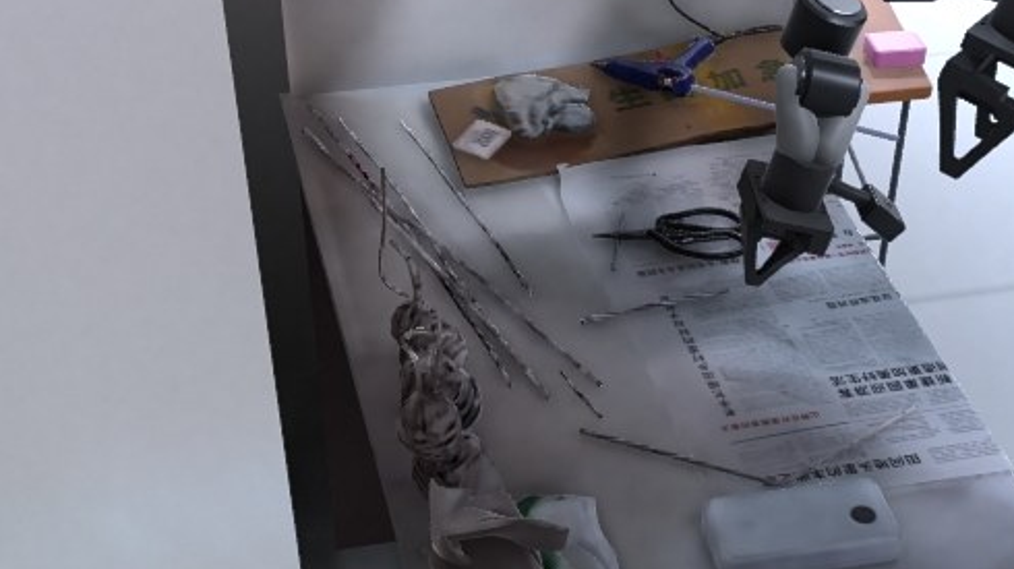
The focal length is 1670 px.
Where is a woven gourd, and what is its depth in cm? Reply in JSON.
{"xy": [435, 445], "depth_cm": 131.6}
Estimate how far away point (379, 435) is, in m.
1.46
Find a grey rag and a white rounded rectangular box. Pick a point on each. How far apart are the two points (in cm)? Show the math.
Grey rag: at (526, 110), depth ≈ 182.9 cm
White rounded rectangular box: at (855, 505), depth ≈ 135.8 cm
Gap in the image plane ≈ 46.8 cm
Depth gap = 182.9 − 135.8 = 47.1 cm
Total distance = √(gap in the image plane² + depth gap²) = √(46.8² + 47.1²) = 66.4 cm
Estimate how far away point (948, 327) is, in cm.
279.5
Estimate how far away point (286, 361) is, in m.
2.70
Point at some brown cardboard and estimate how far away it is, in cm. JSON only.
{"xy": [650, 125], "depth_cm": 184.2}
